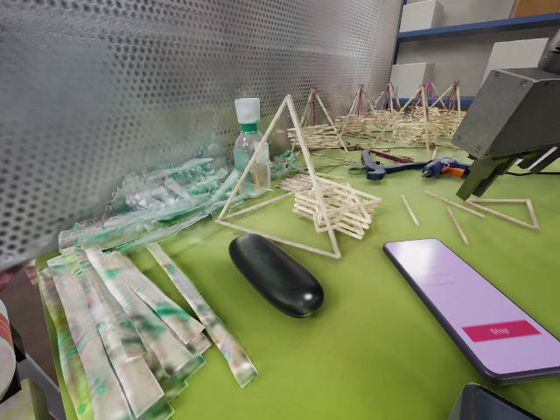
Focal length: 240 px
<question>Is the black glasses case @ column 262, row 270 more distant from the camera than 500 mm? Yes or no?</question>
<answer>no</answer>
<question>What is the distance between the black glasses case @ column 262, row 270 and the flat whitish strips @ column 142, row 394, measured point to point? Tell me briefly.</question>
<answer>122 mm</answer>
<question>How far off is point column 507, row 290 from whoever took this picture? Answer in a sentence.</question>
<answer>The depth is 234 mm.</answer>
